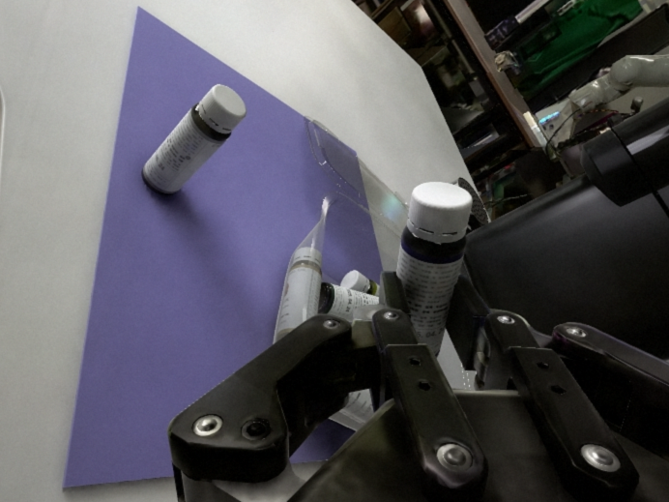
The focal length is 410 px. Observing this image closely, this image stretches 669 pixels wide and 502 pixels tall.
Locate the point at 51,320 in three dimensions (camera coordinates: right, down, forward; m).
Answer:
(-0.125, 0.031, 0.183)

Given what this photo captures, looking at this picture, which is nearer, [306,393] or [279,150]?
[306,393]

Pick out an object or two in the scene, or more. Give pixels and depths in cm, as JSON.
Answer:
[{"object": "white bottle", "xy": [168, 170], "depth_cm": 23.7}]

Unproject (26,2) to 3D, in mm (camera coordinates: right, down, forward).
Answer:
(-184, -149, 251)

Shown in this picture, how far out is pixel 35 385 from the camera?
0.17 meters

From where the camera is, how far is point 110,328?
0.648ft

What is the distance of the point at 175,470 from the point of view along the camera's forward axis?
85 mm

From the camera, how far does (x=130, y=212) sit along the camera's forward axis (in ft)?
0.77

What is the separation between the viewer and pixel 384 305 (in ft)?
0.48

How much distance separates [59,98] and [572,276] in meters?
0.51

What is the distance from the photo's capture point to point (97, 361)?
18.7cm

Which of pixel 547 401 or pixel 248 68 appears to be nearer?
pixel 547 401

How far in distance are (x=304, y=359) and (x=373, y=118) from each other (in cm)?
54.2

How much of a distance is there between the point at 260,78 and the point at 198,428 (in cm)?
39.3

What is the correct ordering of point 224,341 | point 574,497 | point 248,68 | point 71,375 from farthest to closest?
point 248,68
point 224,341
point 71,375
point 574,497

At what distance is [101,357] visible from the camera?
7.42 inches

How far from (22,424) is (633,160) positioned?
1.855 feet

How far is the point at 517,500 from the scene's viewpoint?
2.71 inches
